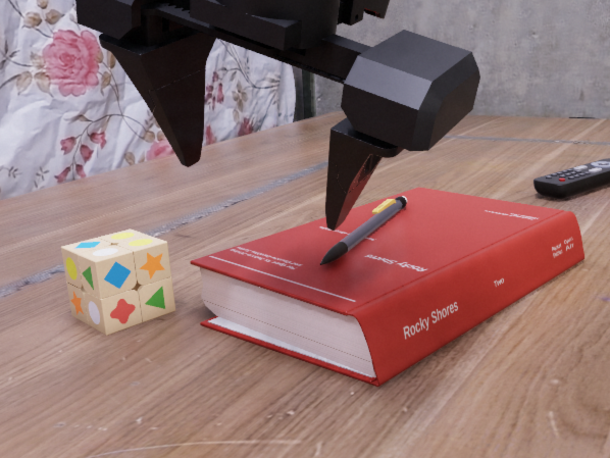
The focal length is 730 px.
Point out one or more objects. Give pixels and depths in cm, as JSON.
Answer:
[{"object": "mechanical pencil", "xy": [401, 202], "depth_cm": 56.2}, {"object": "puzzle cube", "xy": [119, 262], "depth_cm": 47.1}, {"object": "black tv remote", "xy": [587, 173], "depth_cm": 71.6}, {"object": "red book", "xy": [354, 303], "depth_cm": 39.5}]

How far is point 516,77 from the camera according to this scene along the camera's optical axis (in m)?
1.233

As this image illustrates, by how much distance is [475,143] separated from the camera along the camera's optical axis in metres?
1.021

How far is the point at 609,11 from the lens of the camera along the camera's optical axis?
1119 mm

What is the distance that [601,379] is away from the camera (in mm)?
367

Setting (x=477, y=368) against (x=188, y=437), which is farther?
(x=477, y=368)

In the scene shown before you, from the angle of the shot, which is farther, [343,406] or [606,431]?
[343,406]

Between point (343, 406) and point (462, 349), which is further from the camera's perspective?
point (462, 349)

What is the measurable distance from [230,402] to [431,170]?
544mm

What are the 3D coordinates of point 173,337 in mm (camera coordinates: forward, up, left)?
(465, -66, 79)

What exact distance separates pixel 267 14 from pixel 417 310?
186 millimetres

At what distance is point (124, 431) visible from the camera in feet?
1.197

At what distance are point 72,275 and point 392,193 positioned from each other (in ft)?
1.237

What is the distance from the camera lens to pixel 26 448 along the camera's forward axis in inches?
14.17

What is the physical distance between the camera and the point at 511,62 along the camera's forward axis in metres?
1.231

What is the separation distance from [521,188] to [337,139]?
19.71 inches

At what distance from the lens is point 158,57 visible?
0.354 metres

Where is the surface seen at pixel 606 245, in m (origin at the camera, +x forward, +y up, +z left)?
(0.564, -0.013, -0.241)
